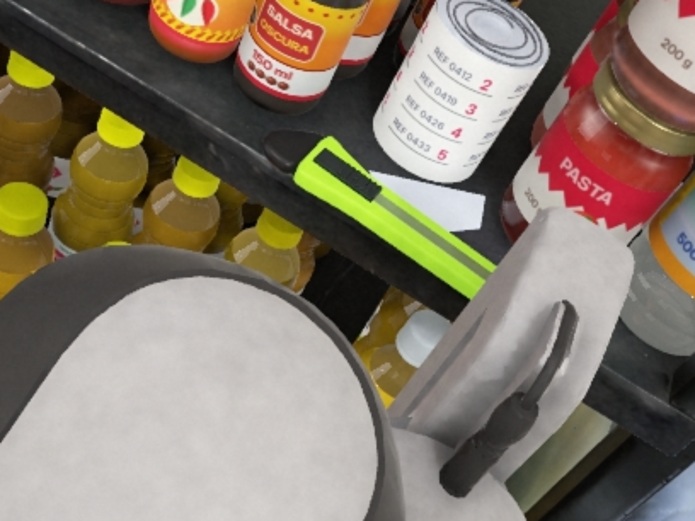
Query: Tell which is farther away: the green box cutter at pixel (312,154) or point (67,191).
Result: When the green box cutter at pixel (312,154) and point (67,191) are compared by camera distance, the farther is point (67,191).
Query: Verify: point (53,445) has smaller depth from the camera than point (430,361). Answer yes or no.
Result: Yes.
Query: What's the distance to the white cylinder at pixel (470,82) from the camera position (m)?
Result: The white cylinder at pixel (470,82) lies at roughly 0.436 m from the camera.
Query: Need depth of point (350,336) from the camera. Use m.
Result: In this image, the depth of point (350,336) is roughly 0.891 m.
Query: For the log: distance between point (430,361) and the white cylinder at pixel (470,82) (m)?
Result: Taking depth into account, point (430,361) and the white cylinder at pixel (470,82) are 0.133 m apart.
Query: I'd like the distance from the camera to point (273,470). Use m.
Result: The camera's distance to point (273,470) comes out to 0.177 m.
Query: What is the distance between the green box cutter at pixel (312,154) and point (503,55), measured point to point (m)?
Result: Point (503,55) lies at a distance from the green box cutter at pixel (312,154) of about 0.097 m.
